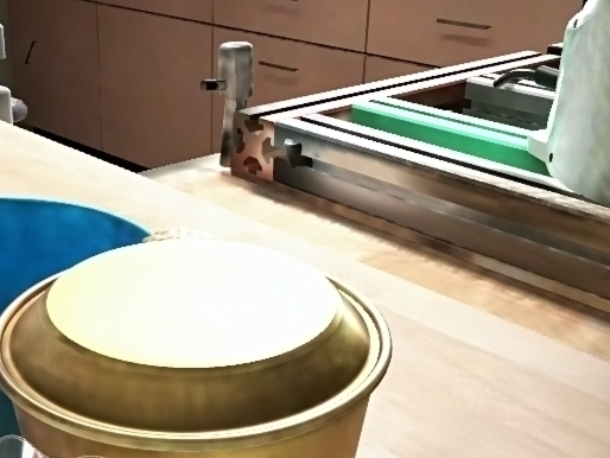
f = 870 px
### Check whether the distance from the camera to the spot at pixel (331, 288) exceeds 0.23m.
No.

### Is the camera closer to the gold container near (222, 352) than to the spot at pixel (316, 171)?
Yes.

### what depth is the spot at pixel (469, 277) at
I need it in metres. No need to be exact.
0.46m.

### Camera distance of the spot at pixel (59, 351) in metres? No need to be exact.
0.14m.

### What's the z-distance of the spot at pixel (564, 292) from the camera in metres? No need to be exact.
0.44m.

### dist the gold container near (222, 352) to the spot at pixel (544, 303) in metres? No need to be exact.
0.33m.

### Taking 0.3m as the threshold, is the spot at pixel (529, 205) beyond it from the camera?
Yes.

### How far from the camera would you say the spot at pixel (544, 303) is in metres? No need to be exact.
0.44m.

